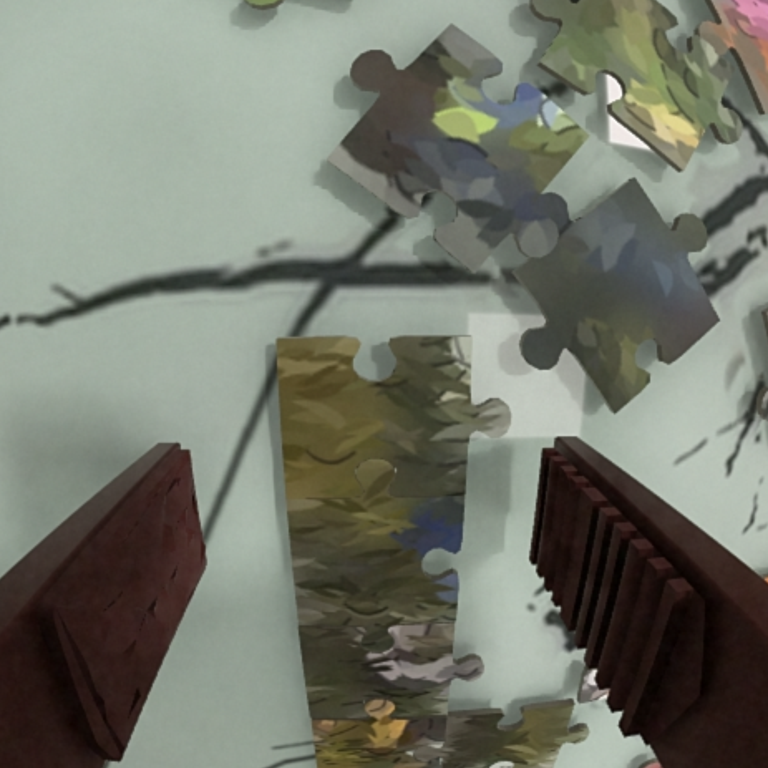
Query: Give the distance from the end effector fingertips to the olive puzzle strip at pixel (400, 450). Answer in a sentence.
Result: It's 0.5 inches.
Query: From the fingertips, how far forward (along the gripper axis) is the point at (388, 508)? Tell me briefly.
Result: About 0.3 inches along the axis.
Query: The point at (461, 178) - up or down from the gripper's centerline in the wrist image? Answer in a sentence.
Result: Shift up.
